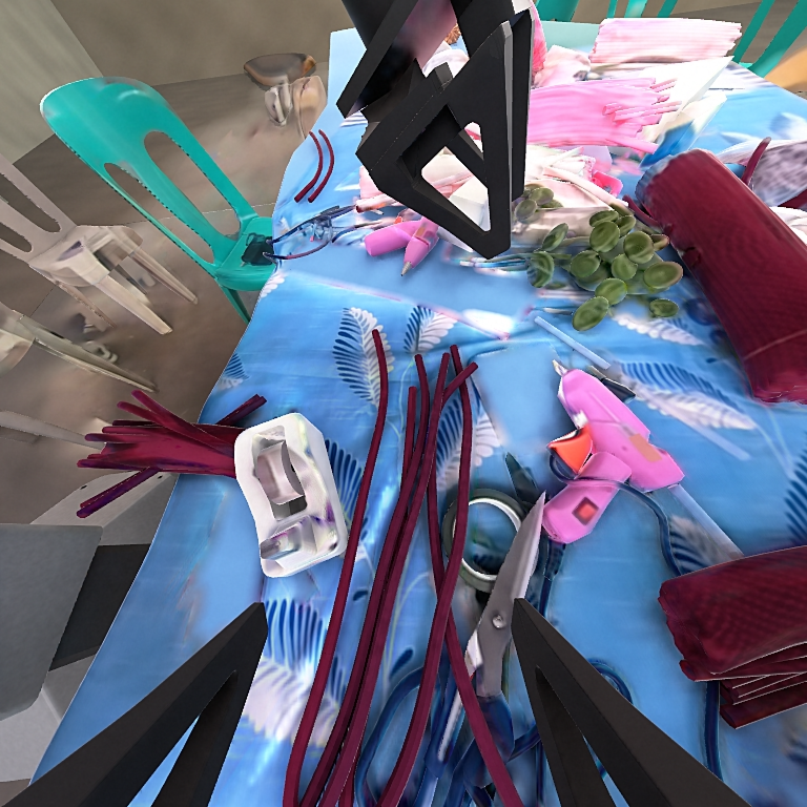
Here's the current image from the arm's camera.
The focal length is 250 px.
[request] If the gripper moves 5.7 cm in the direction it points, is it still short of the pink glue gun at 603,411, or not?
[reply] yep
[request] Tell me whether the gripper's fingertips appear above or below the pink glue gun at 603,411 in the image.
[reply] below
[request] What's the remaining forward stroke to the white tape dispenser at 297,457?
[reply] 9.3 cm
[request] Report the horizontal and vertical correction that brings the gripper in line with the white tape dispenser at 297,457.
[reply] 6.7 cm left, 1.1 cm up
